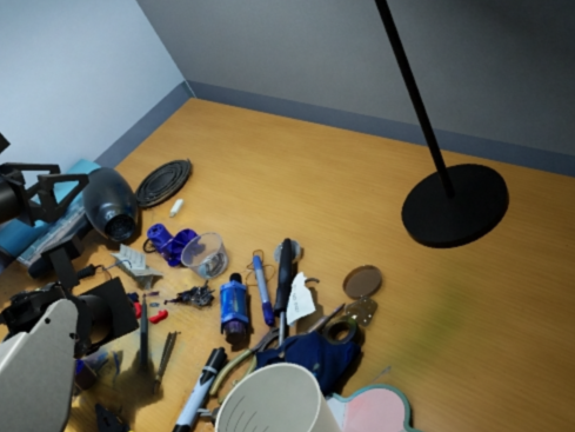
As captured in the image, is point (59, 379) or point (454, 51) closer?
point (59, 379)

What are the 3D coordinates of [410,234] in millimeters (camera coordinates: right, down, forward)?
(156, 24, 1028)

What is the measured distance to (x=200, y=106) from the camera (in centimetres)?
153.6

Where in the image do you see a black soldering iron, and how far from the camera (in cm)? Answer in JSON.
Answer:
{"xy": [283, 292], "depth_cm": 103.8}

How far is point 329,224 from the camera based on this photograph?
1.128 metres

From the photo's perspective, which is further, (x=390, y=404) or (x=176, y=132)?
(x=176, y=132)

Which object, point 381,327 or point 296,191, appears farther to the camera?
point 296,191

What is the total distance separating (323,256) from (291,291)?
0.074m

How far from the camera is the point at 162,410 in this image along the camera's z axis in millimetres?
1015

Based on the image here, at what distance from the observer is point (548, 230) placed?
947 mm

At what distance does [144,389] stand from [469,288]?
43.1 centimetres

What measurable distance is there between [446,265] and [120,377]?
451 millimetres

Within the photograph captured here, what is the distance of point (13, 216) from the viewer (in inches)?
46.36

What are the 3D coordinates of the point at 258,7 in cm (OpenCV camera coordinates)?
(-4.5, -31.6, 122.6)

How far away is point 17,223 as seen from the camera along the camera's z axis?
1.415 m

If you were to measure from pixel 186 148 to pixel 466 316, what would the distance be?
69.3 cm

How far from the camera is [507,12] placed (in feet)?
2.902

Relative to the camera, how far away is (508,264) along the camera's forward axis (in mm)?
937
